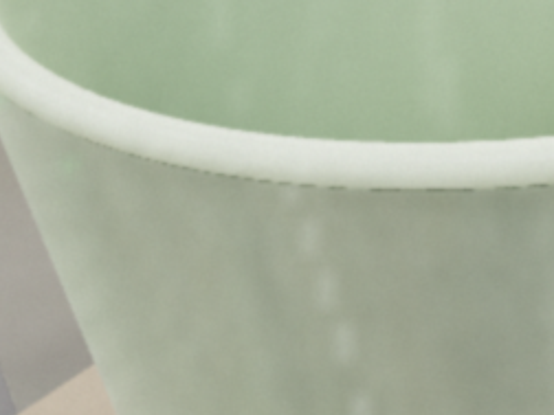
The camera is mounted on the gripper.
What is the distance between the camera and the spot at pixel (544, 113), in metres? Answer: 0.16
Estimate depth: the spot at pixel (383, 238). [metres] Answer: 0.07
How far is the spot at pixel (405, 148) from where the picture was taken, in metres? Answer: 0.07
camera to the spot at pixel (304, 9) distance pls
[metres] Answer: 0.15
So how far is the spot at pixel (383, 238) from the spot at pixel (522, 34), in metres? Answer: 0.09
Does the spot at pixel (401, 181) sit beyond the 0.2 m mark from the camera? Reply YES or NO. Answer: NO
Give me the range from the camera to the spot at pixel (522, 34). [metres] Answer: 0.15
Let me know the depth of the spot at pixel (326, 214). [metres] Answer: 0.07
